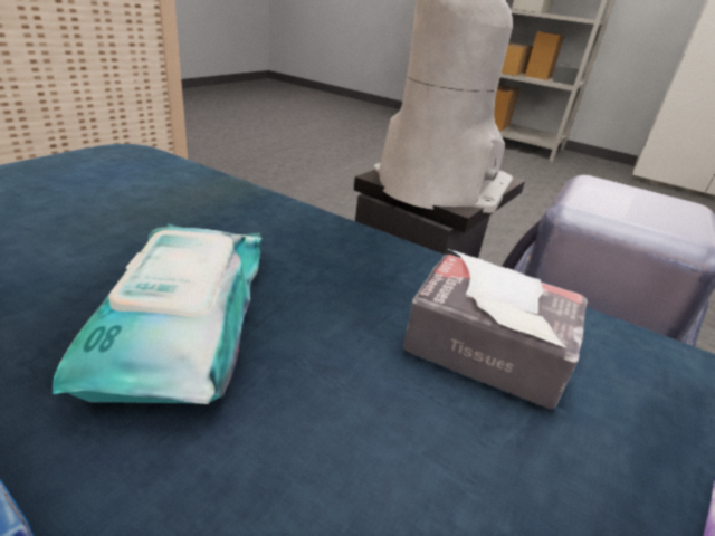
(1) What's the depth of the point at x=708, y=515 in this frame?
Solution: about 26.3 cm
(2) What's the depth of the teal wet wipes pack at x=161, y=306 in this frame?
Solution: about 29.0 cm
(3) What's the depth of the point at x=45, y=346 in this frame?
Solution: about 32.3 cm
(4) What's the depth of the point at x=160, y=448 in this frame?
Solution: about 26.5 cm
(5) What's the depth of the point at x=502, y=199 in this frame?
Solution: about 63.5 cm
(6) What's the depth of the point at x=19, y=456 in this frame?
Solution: about 25.2 cm
